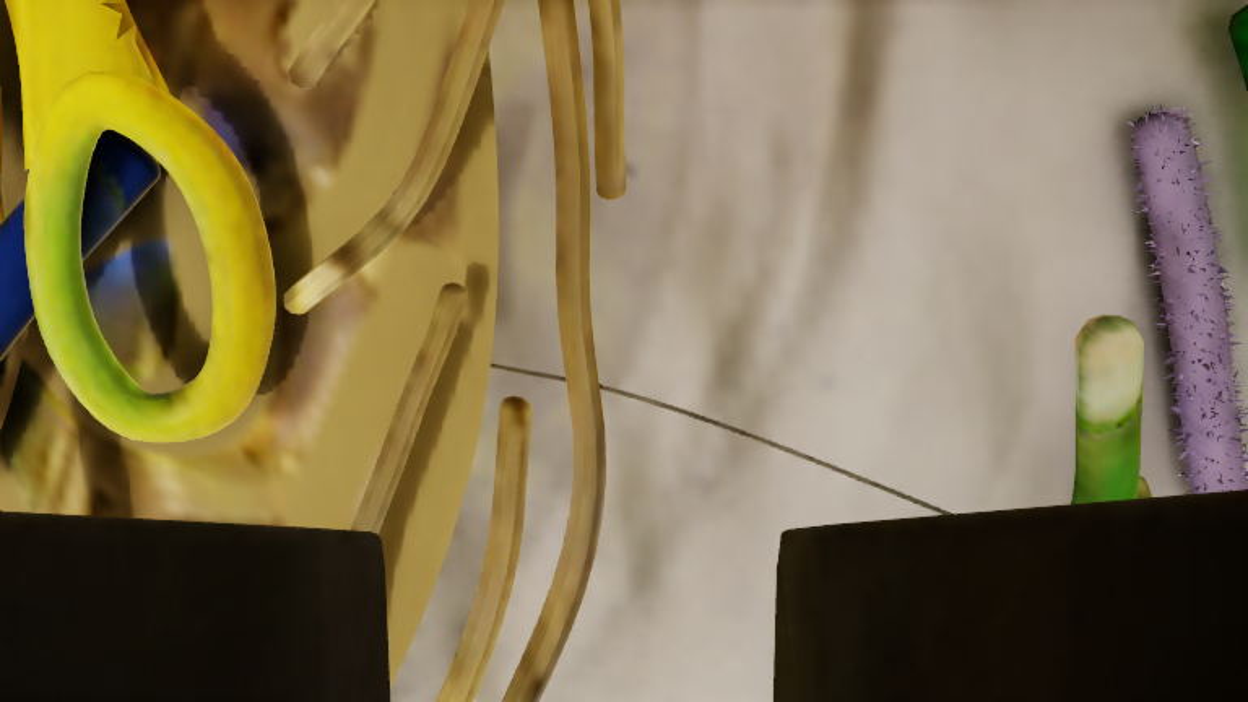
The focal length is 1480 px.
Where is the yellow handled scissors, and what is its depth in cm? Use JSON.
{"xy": [112, 82], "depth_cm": 14.7}
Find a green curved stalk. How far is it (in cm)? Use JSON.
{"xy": [1097, 431], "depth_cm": 17.2}
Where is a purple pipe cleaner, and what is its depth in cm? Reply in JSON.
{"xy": [1164, 173], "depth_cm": 18.8}
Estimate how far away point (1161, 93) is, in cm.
19.4
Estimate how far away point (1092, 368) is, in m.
0.17
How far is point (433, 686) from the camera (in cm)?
21.1
